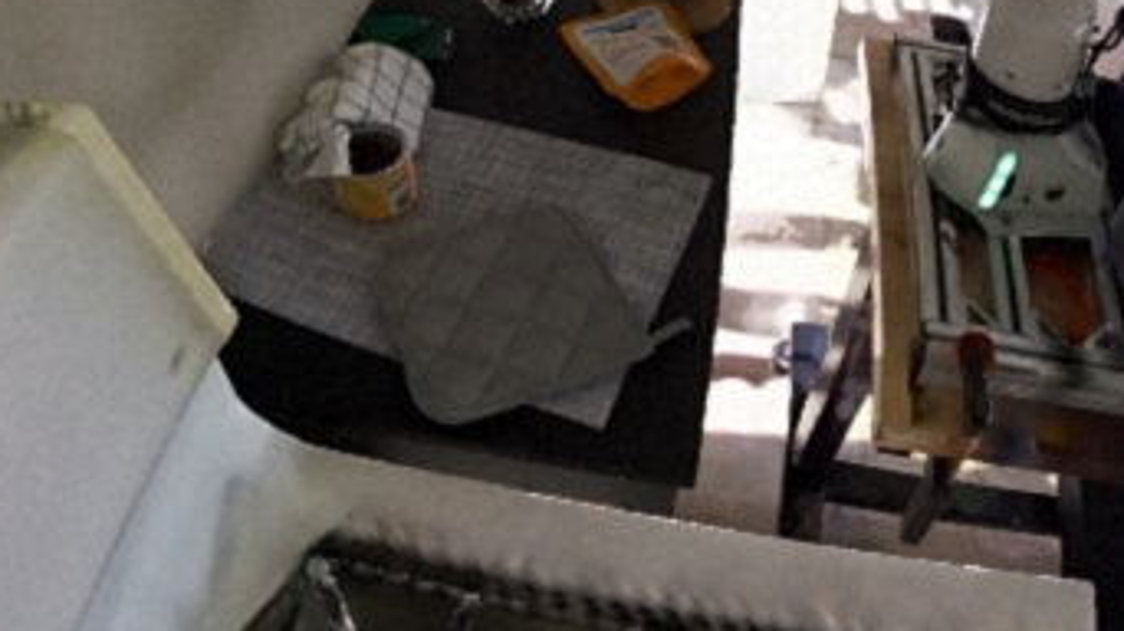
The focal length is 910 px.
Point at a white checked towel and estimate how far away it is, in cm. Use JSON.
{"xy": [340, 90], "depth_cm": 95.0}
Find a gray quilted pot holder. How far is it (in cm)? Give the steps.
Position in the image: (455, 327)
Edge pixels: (397, 349), (614, 273)
Apparent size = √((614 − 397)² + (349 − 273)²) = 230 px
Actual size ≈ 21.3 cm
Distance from the camera = focal length × actual size ÷ apparent size = 910 × 21.3 ÷ 230 = 84.3 cm
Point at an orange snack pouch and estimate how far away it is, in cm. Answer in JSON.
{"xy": [658, 67], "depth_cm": 97.5}
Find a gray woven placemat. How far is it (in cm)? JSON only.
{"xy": [304, 251], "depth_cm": 92.0}
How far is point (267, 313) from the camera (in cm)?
87.5
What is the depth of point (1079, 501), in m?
1.15
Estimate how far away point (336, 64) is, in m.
1.00
